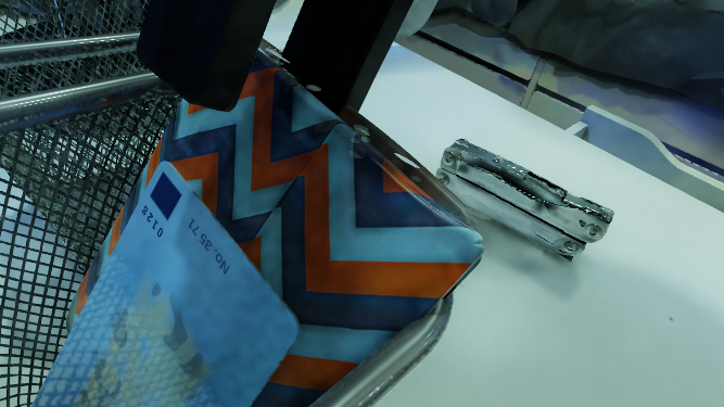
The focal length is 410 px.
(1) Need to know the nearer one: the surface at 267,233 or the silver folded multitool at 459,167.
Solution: surface at 267,233
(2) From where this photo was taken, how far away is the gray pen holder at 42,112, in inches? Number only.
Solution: 3.6
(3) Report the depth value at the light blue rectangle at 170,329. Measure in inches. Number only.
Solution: 3.4
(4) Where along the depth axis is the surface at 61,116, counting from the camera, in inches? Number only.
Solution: 3.7
